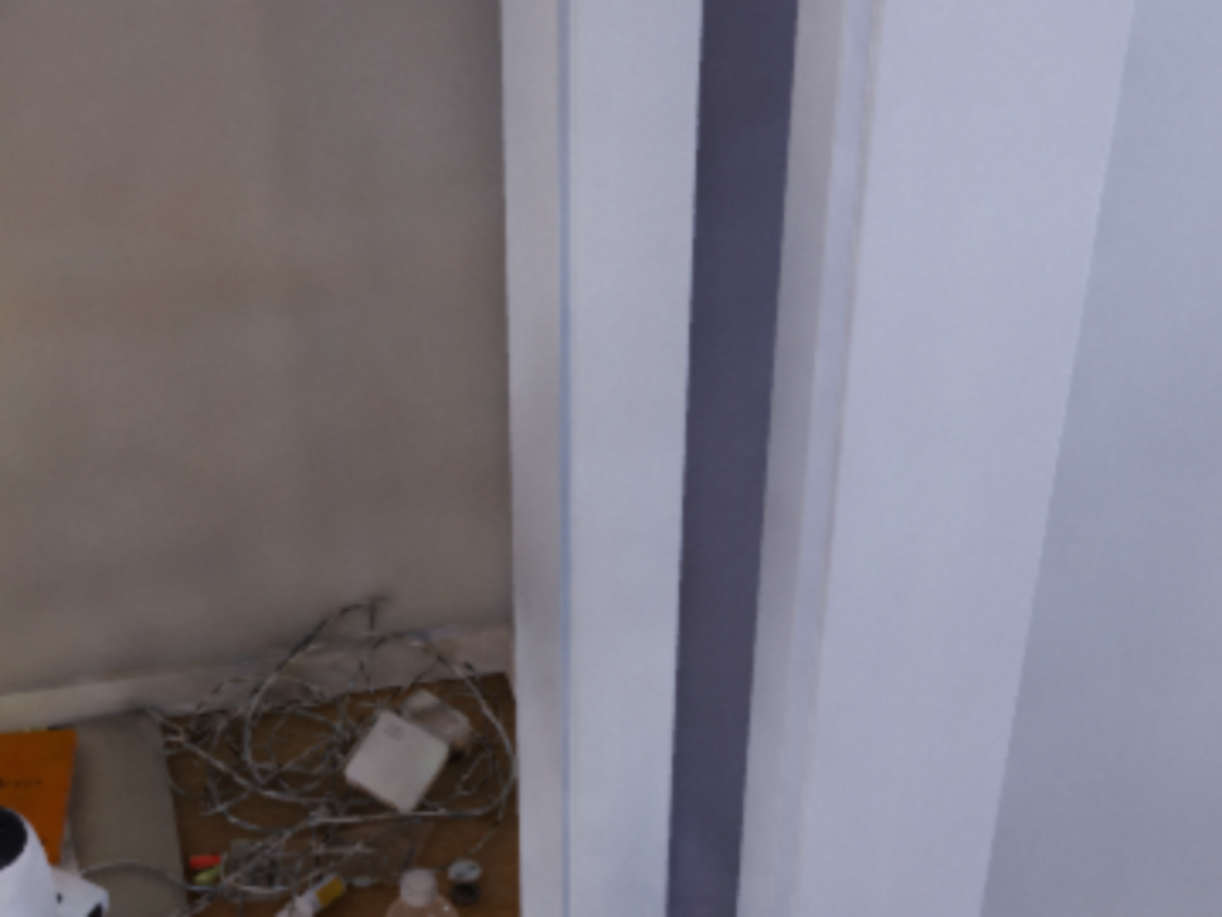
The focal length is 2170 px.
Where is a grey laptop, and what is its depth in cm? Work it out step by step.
Pixel: (144, 830)
Edges: (78, 840), (176, 824)
Span in the image = sqrt((176 - 78)**2 + (840 - 824)**2) = 99 px
True span ~ 8.6 cm
Depth = focal length * true span / span in the image = 2170 * 8.6 / 99 = 188.5 cm
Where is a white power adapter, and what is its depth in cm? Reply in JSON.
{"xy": [405, 759], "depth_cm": 195.7}
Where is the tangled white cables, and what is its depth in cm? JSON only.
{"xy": [273, 769], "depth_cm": 199.8}
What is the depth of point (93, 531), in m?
1.94
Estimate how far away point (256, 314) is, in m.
1.85
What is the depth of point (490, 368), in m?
1.94
